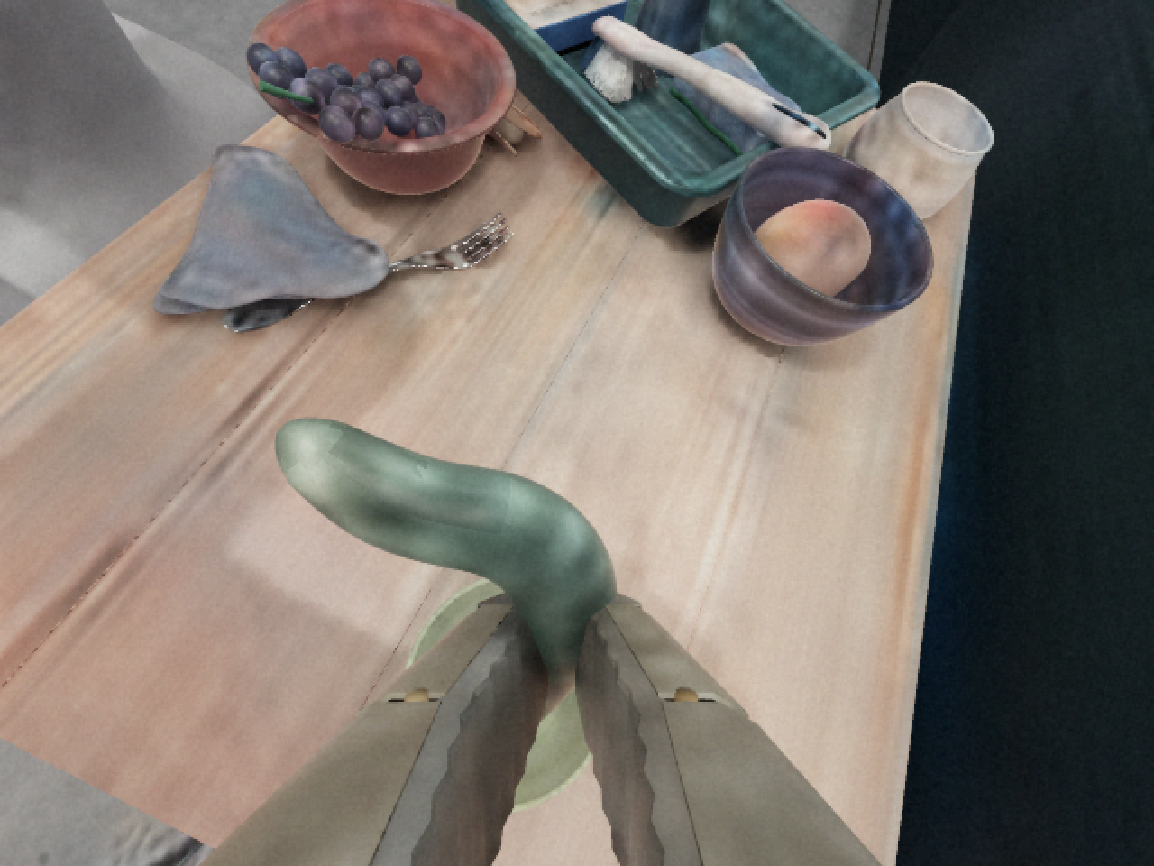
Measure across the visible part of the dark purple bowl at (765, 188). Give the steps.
True span: about 13.9 cm
Edge pixels: (721, 220), (925, 288)
Span in the image = sqrt((925 - 721)^2 + (288 - 220)^2) = 215 px
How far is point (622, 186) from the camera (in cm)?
37.9
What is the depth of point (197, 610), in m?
0.234
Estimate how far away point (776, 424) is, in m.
0.341
